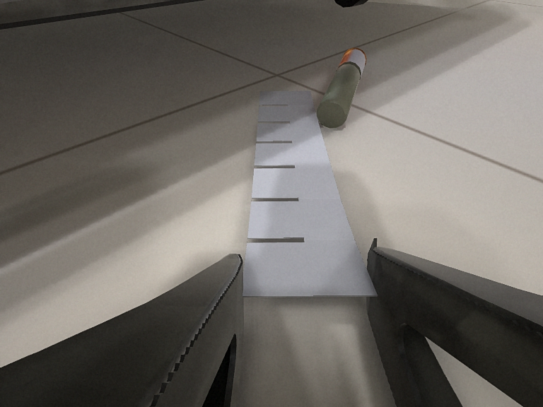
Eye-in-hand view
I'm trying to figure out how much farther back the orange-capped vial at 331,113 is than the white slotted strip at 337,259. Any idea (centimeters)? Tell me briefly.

That's about 6.4 centimeters.

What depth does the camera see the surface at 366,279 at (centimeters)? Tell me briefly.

About 6.7 centimeters.

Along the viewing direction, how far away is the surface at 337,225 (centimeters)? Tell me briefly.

I'd estimate 8.5 centimeters.

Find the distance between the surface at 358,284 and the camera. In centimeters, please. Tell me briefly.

6.5 centimeters from the camera.

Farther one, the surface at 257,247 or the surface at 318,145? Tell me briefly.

I'd go with the surface at 318,145.

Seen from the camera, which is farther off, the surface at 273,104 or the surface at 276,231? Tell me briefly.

The surface at 273,104.

